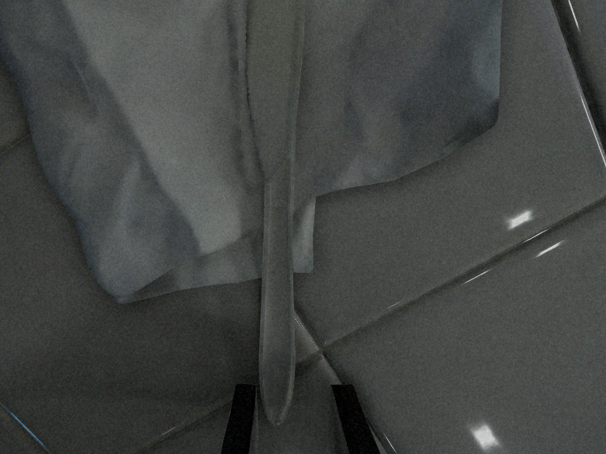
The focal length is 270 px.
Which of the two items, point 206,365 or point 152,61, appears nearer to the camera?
point 152,61

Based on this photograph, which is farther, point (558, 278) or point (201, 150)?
point (558, 278)

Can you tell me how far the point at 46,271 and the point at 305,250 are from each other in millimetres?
85

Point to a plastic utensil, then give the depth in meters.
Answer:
(269, 29), 0.068 meters

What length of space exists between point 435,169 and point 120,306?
0.367 ft

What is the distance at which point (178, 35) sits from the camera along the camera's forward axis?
0.209 feet

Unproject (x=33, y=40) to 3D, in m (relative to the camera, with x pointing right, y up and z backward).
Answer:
(-0.063, 0.044, -0.057)

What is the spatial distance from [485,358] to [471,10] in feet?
0.359

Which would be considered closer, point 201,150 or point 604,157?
point 201,150

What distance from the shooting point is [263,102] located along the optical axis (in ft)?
0.237

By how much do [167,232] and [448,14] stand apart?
0.313ft

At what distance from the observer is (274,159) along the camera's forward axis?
0.076 m

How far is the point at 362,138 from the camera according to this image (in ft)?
0.256

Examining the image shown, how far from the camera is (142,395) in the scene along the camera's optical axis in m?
0.093

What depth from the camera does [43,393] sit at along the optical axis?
0.089 meters

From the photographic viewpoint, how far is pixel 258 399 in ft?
0.324

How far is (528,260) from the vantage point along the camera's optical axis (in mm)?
98

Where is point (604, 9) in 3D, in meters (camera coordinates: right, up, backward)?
(0.083, 0.061, -0.085)
